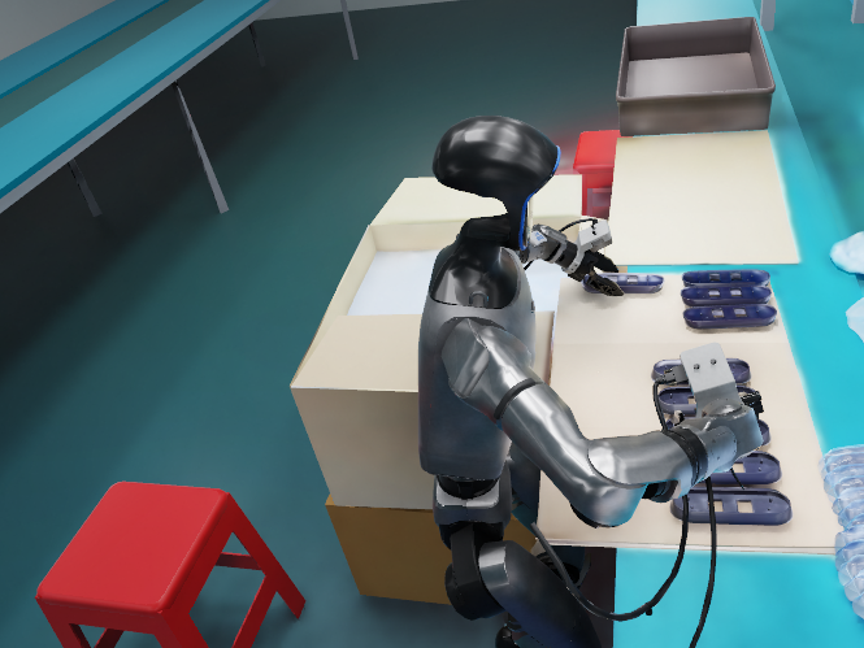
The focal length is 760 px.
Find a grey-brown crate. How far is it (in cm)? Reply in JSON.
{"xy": [702, 87], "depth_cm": 218.2}
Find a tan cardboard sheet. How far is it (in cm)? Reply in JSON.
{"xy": [673, 203], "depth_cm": 168.8}
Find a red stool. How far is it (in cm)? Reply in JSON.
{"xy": [157, 581], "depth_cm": 141.9}
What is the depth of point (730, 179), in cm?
173.4
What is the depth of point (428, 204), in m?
1.939
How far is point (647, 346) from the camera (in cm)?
130.6
